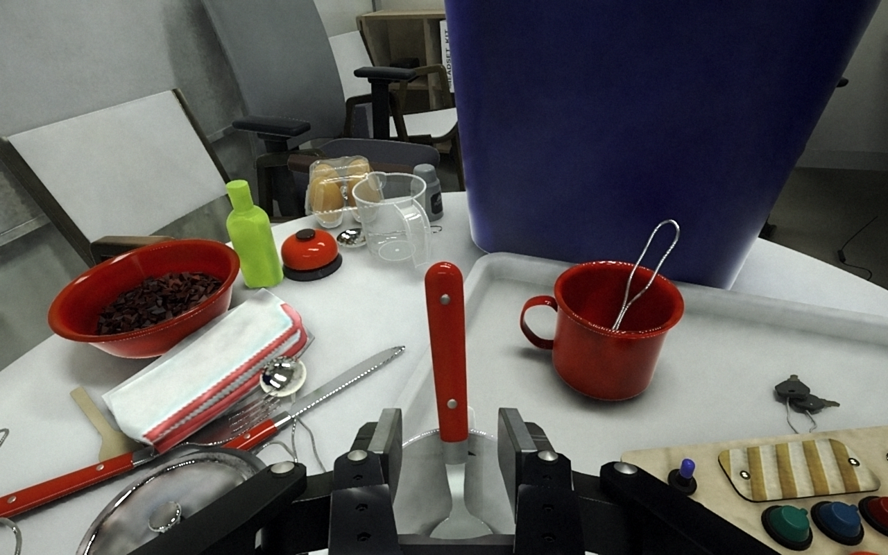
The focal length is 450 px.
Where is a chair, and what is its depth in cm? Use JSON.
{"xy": [114, 199], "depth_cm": 108.1}
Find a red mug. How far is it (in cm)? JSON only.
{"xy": [581, 326], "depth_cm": 31.9}
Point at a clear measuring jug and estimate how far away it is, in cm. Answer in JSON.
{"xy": [387, 214], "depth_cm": 48.3}
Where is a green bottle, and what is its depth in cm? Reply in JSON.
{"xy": [246, 238], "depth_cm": 47.0}
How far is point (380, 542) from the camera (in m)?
0.08
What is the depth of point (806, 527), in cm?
22.9
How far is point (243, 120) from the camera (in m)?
1.26
